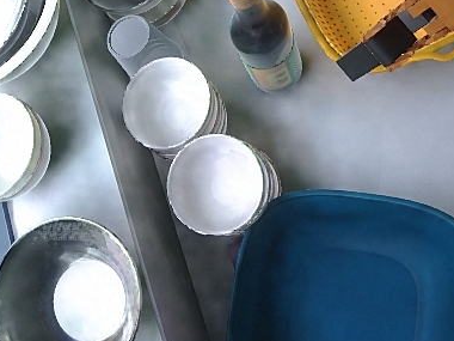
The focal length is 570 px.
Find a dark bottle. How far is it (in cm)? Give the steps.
Pixel: (267, 20)
Endpoints: (240, 57), (292, 33)
Span in the image = sqrt((292 - 240)^2 + (57 - 33)^2) = 57 px
Real span ≈ 6.4 cm
Depth = focal length * real span / span in the image = 570 * 6.4 / 57 = 64.0 cm
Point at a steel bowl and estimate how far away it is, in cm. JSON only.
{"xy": [31, 329], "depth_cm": 61.5}
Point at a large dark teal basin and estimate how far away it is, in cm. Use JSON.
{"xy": [353, 298], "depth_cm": 68.4}
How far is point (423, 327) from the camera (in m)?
0.649
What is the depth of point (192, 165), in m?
0.687
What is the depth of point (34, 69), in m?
0.703
